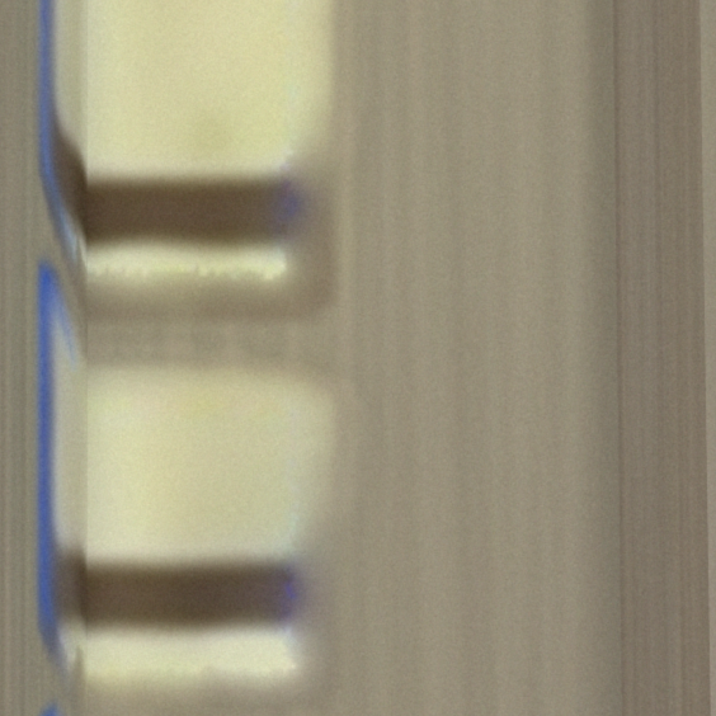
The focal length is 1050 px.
Which is the more distant of the point at 306,587 and the point at 677,660?
1. the point at 306,587
2. the point at 677,660
1. the point at 306,587
Estimate the camera's range to the point at 498,656.
1. 23cm
2. 12cm
3. 43cm
4. 6cm
2. 12cm
Give me the direct distance from the point at 43,396 to the point at 498,656.
1. 6cm
2. 12cm
1. 6cm
What depth would a depth sensor at the camera report for the point at 43,396?
1. 10cm
2. 5cm
1. 10cm
How far back from the lens is the point at 429,648?
1. 50cm
2. 24cm
3. 6cm
4. 12cm
4. 12cm
